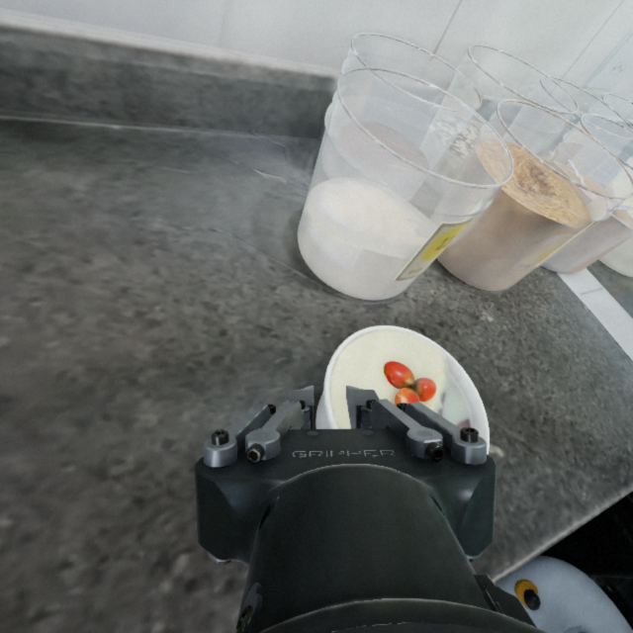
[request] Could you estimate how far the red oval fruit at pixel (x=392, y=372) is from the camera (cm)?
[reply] around 28.6 cm
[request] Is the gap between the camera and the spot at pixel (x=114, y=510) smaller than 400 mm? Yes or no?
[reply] yes
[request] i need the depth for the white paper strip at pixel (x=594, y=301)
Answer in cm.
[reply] around 56.2 cm
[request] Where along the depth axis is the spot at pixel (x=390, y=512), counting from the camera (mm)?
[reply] around 71 mm
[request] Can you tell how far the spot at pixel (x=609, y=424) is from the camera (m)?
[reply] around 0.427 m
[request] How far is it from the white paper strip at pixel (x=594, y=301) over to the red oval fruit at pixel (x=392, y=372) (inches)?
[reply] around 18.1 in
